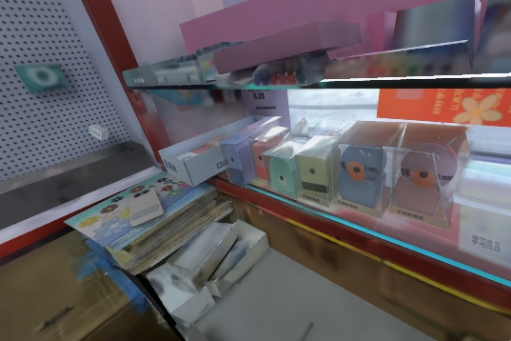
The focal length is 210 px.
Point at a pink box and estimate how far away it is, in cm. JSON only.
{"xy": [317, 39], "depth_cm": 19.7}
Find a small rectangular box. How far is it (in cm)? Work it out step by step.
Position in the image: (205, 245)
Endpoints: (190, 238), (220, 261)
Size in pixels = √((220 − 190)² + (261 − 238)²) = 38 px
Physical size ≈ 10.1 cm
Depth = focal length × physical size ÷ size in pixels = 210 × 10.1 ÷ 38 = 55.8 cm
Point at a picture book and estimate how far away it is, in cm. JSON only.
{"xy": [108, 223], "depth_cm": 50.7}
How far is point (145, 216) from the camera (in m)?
0.50
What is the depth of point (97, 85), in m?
0.80
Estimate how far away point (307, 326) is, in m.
0.46
